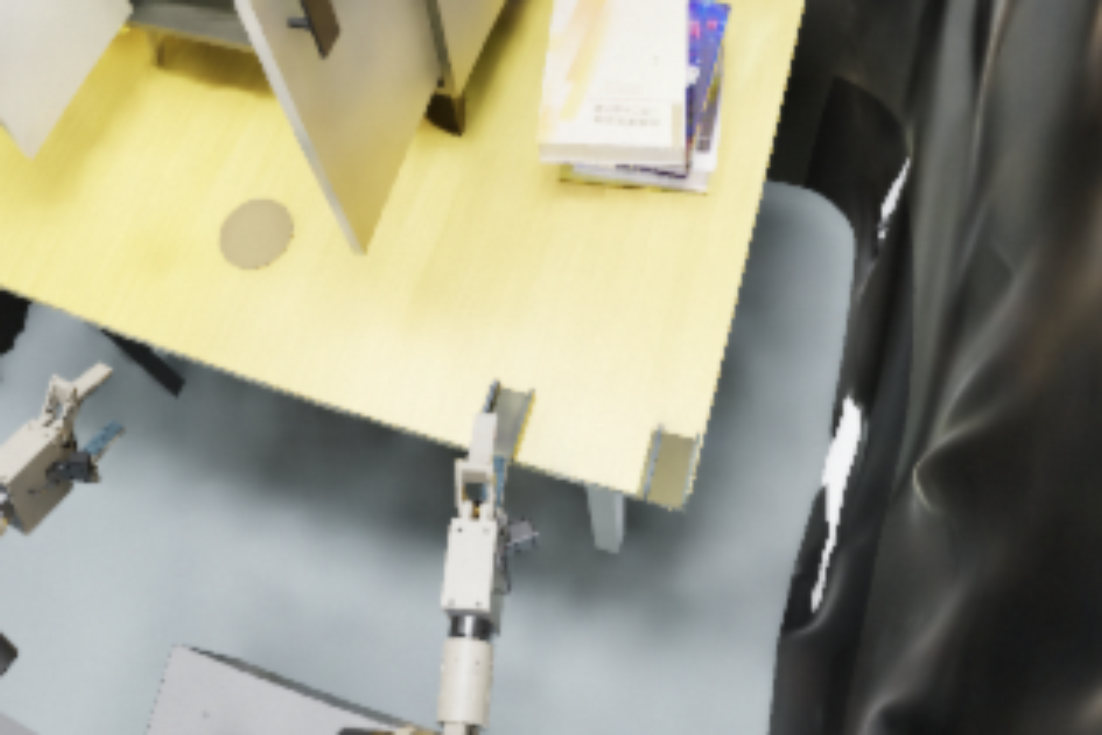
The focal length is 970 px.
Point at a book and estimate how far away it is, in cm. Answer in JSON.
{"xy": [603, 43], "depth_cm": 112.1}
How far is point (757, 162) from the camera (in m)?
1.19
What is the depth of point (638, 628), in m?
1.61
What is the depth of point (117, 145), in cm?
115.0
